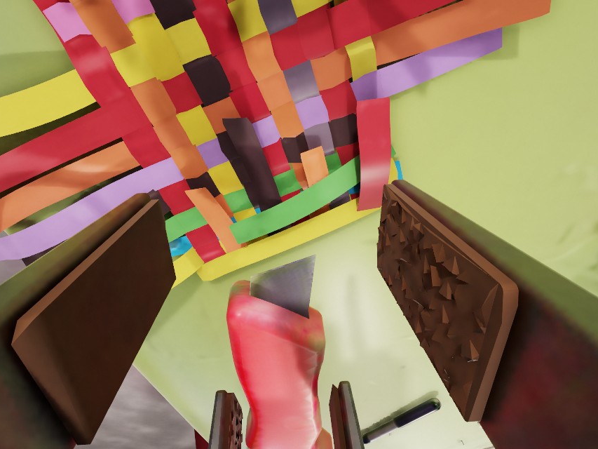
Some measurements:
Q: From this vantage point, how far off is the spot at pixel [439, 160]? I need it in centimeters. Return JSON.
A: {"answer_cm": 18}
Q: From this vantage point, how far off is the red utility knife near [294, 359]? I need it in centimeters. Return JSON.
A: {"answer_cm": 10}
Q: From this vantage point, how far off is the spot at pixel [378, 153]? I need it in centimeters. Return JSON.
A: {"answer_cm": 15}
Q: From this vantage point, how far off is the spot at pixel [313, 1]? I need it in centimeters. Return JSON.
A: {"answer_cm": 12}
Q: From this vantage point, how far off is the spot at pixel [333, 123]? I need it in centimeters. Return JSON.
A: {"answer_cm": 16}
